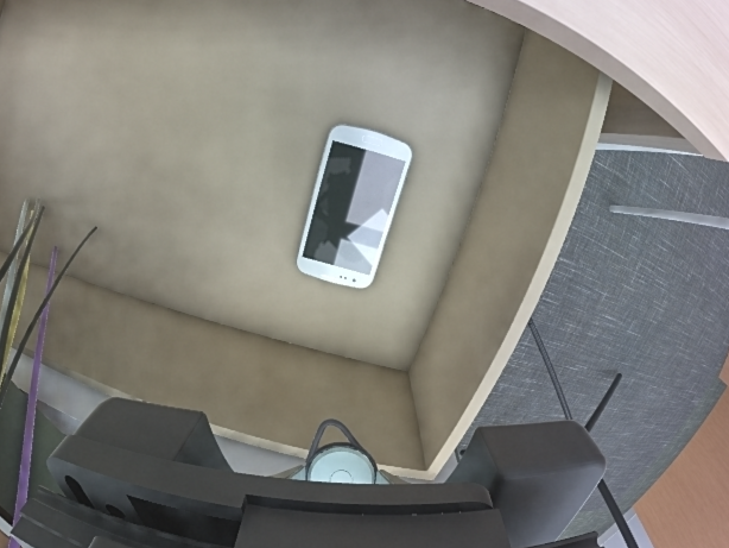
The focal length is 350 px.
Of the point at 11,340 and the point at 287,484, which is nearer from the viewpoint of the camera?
the point at 287,484

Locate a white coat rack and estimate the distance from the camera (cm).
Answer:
(709, 221), 39.9 cm

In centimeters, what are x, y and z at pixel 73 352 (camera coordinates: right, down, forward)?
(-23.0, 5.8, 20.8)

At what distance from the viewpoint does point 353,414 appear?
0.856 ft

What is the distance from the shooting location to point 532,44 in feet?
0.718

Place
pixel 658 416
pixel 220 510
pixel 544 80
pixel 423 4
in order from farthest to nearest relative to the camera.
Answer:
pixel 658 416, pixel 423 4, pixel 544 80, pixel 220 510

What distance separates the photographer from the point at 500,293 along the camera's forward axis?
0.675 ft

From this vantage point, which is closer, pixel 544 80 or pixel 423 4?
pixel 544 80

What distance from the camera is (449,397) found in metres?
0.231

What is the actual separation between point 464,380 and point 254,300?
7.75 inches

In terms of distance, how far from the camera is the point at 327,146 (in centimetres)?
26.1

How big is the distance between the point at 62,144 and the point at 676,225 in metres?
1.362

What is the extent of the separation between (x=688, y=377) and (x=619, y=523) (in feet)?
3.268

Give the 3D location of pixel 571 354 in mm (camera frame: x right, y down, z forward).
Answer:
(625, 230, 921)

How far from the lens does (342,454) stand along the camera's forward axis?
14.0 centimetres

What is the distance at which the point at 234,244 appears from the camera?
294 mm

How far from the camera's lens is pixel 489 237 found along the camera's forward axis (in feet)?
0.792

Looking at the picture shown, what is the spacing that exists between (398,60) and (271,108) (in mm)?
108

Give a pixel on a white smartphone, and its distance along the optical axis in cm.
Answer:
(336, 214), 27.9 cm
